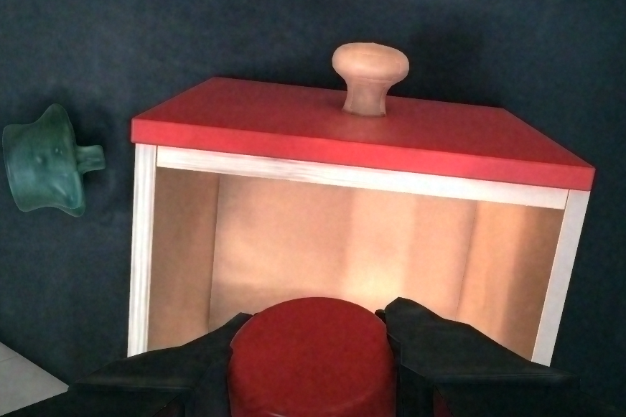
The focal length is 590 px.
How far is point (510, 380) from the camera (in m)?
0.051
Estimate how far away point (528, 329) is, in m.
0.160
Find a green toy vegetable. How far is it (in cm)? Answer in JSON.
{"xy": [47, 143], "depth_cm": 20.3}
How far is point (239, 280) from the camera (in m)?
0.240
